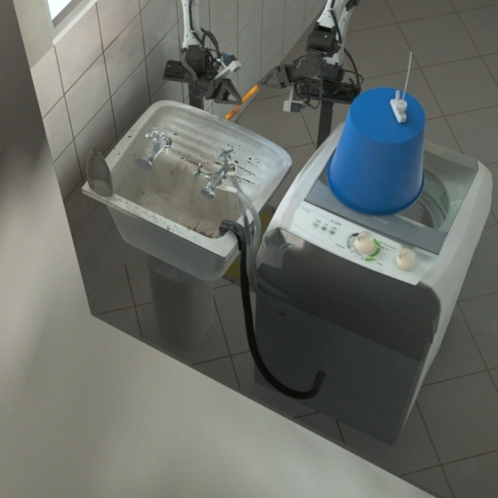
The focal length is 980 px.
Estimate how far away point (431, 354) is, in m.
3.291
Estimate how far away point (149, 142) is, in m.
3.287
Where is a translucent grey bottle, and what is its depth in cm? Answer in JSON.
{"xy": [95, 162], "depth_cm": 293.3}
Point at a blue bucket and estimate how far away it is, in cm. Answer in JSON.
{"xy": [366, 182], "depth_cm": 278.4}
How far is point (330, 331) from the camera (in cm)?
304.3
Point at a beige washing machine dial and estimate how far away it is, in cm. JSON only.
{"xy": [366, 245], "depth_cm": 274.1}
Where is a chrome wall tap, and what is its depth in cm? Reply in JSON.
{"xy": [145, 162], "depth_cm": 274.7}
